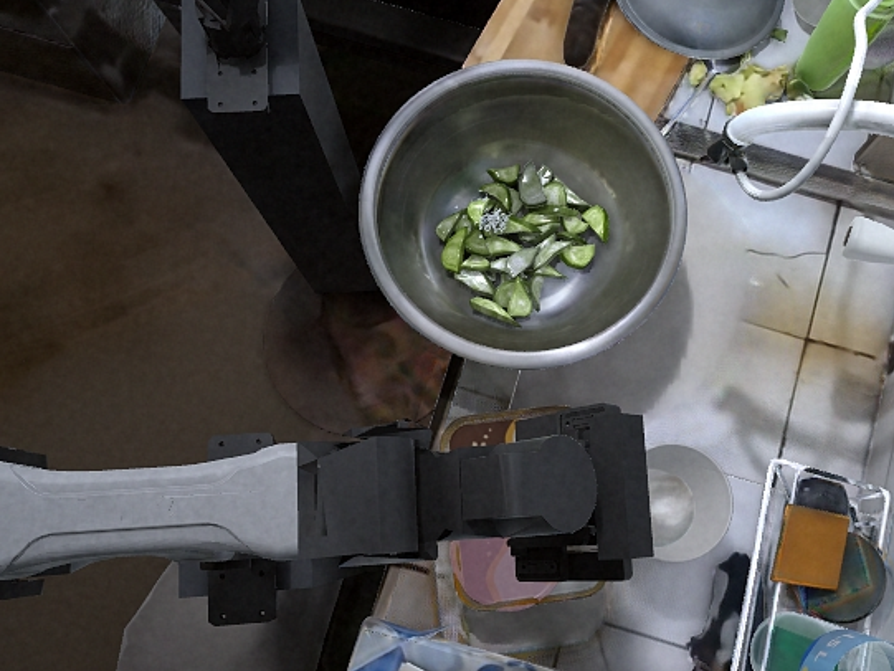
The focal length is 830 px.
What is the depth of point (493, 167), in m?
0.975
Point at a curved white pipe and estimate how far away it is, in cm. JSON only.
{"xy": [871, 113], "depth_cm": 56.7}
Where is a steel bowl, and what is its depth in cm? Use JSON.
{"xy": [646, 176], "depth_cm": 92.1}
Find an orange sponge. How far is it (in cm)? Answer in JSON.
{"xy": [815, 536], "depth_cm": 86.7}
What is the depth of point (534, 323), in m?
0.934
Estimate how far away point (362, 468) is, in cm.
46.8
